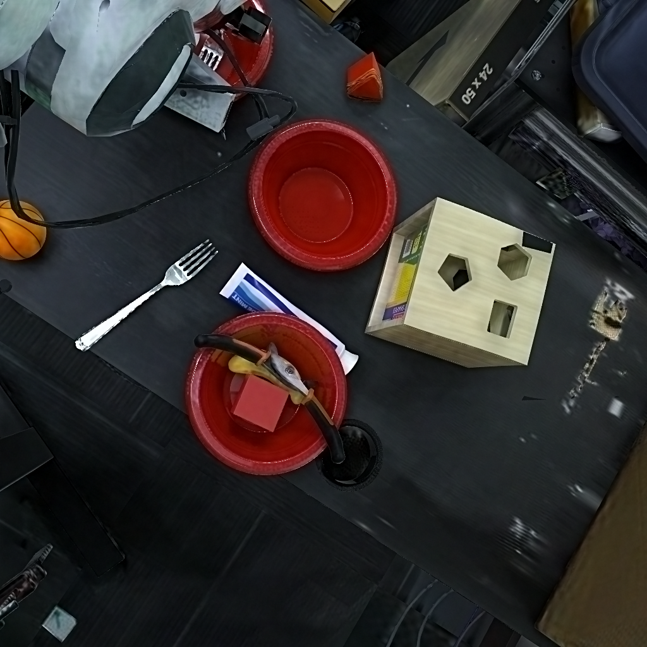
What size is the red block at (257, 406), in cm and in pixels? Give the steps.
Real size ≈ 4.7 cm
Opposite edges: (250, 422), (269, 382)
Apparent size = √((269 - 250)² + (422 - 382)²) = 44 px
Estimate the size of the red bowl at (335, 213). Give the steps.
Real size ≈ 17.7 cm
Opposite edges: (288, 125), (357, 264)
Apparent size = √((357 - 288)² + (264 - 125)²) = 155 px
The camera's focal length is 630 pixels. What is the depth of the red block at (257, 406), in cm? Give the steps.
Distance = focal length × real size / apparent size = 630 × 4.7 / 44 = 67.3 cm
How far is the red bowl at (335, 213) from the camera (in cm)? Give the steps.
Distance = focal length × real size / apparent size = 630 × 17.7 / 155 = 71.9 cm
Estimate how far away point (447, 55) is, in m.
1.10
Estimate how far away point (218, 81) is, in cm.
54.0
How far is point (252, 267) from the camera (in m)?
0.74
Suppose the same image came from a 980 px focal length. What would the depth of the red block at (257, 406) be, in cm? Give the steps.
Distance = focal length × real size / apparent size = 980 × 4.7 / 44 = 104.7 cm
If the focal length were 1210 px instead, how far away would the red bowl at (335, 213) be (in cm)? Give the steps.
Distance = focal length × real size / apparent size = 1210 × 17.7 / 155 = 138.2 cm
